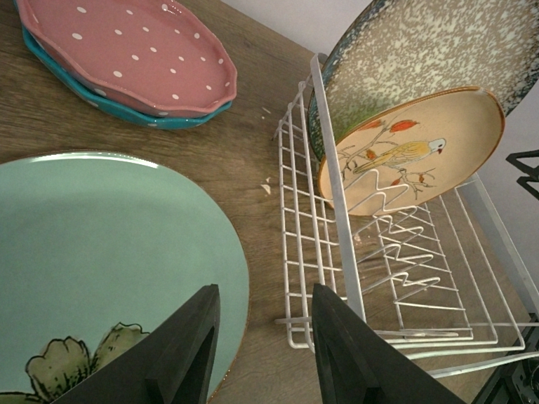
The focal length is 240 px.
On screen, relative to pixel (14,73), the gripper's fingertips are lower.
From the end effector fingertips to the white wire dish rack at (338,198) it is 106 mm.
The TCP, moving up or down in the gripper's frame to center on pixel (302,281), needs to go 73 mm down.
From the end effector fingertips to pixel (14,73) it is 271 mm.
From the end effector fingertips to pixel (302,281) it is 118 mm.
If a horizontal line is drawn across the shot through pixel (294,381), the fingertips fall above it.
